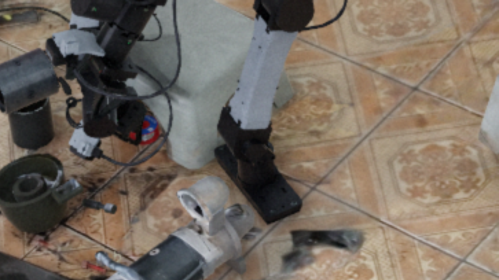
Can the hand, opened 30 cm, get around the dark green housing @ (37, 183)?
=> yes
How far away from the viewer does the dark green housing @ (37, 183) sit? Report lengths in cm.
=> 358
